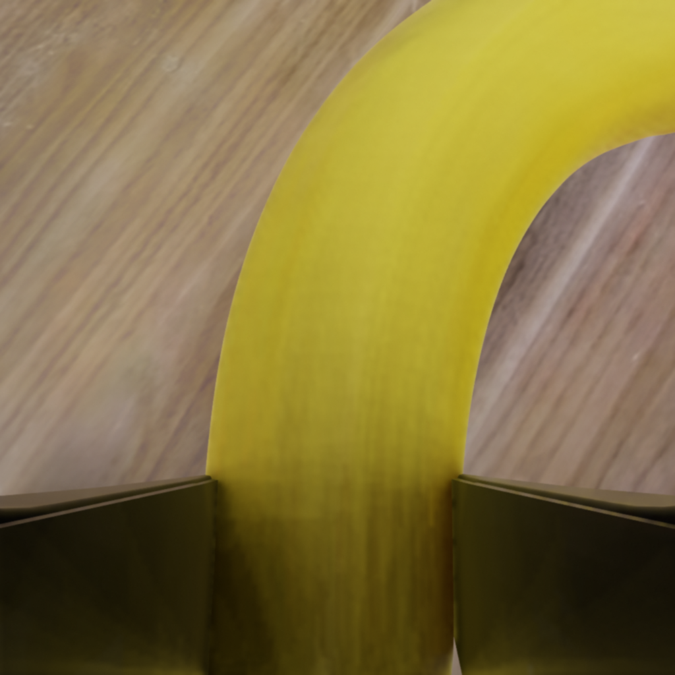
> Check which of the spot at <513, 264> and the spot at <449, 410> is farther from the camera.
The spot at <513, 264>
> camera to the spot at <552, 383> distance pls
Approx. 0.253 meters
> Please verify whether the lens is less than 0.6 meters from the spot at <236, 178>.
Yes
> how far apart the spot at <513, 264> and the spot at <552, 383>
Approx. 0.044 meters
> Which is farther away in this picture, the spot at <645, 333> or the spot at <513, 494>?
The spot at <645, 333>
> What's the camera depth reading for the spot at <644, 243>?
Approx. 0.270 meters
